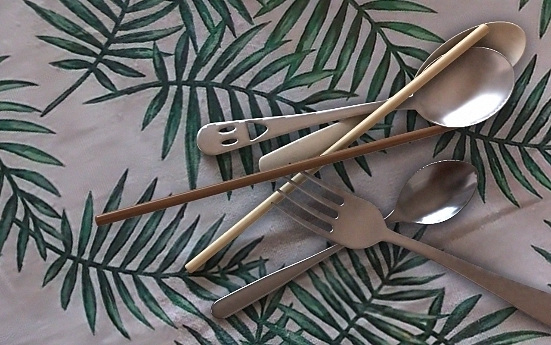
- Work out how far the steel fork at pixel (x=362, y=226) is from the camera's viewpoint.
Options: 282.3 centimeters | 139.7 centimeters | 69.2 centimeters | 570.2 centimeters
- 69.2 centimeters
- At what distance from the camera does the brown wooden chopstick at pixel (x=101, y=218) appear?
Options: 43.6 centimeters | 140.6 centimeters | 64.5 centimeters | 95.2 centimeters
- 64.5 centimeters
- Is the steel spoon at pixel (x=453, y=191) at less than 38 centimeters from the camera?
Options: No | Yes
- No
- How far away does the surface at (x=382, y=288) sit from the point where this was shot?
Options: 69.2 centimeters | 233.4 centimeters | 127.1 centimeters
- 69.2 centimeters
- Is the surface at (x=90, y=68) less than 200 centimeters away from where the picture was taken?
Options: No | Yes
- Yes
